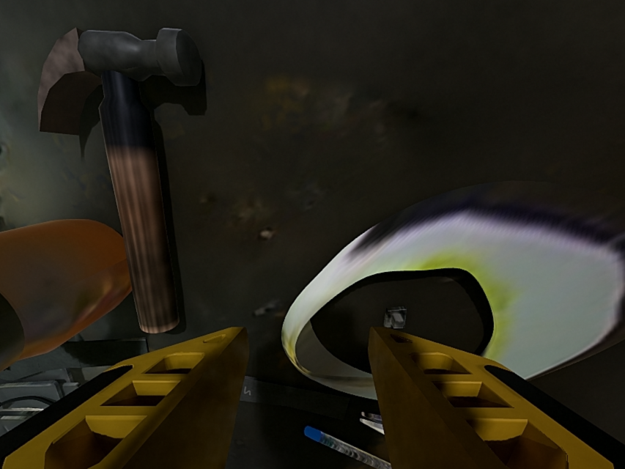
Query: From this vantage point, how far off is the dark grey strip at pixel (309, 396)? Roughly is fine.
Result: 22 cm
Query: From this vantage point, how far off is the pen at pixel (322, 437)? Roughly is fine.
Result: 23 cm
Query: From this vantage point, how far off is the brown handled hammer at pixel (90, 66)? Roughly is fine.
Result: 13 cm
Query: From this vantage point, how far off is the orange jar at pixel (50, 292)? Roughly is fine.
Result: 13 cm
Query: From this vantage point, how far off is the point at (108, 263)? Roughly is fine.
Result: 16 cm
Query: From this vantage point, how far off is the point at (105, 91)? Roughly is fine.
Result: 14 cm
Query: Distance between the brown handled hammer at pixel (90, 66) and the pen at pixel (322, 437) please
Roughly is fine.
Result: 33 cm
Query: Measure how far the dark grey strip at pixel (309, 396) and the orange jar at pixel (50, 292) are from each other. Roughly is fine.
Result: 20 cm
